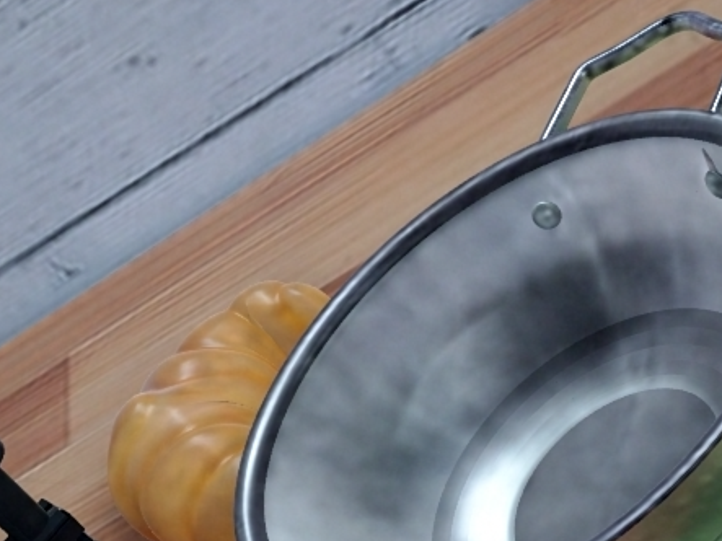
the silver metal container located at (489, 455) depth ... 42.1 centimetres
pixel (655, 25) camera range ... 42.8 centimetres
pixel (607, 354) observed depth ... 42.1 centimetres
